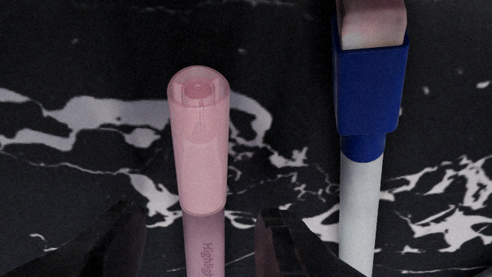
Prompt: How far is the point at (x=202, y=13) beyond where the jaws currently end, along the gripper axis?
Response: 1.0 cm

Prompt: How far is the point at (x=410, y=251) beyond where the jaws currently end, along the gripper axis?
Response: 1.0 cm

Prompt: How far is the point at (x=255, y=3) beyond where the jaws currently end, along the gripper axis?
Response: 1.0 cm

Prompt: sideways move needed to align with the point at (x=410, y=251)?
Response: 6.1 cm to the right

